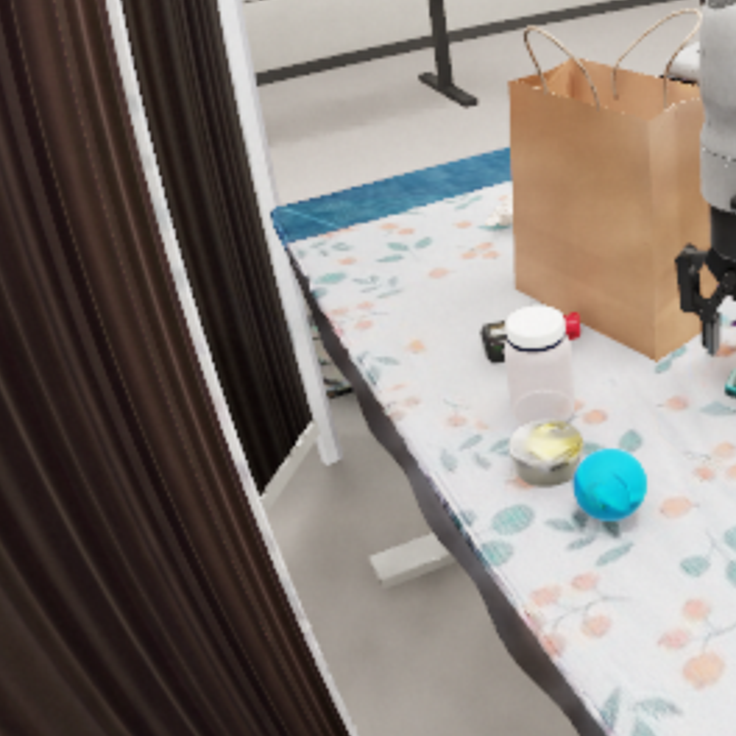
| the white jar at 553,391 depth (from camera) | 73.9 centimeters |
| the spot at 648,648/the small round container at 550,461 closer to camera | the spot at 648,648 |
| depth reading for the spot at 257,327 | 161.8 centimeters |
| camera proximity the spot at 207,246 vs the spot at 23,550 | the spot at 23,550 |
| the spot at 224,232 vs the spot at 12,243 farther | the spot at 224,232 |
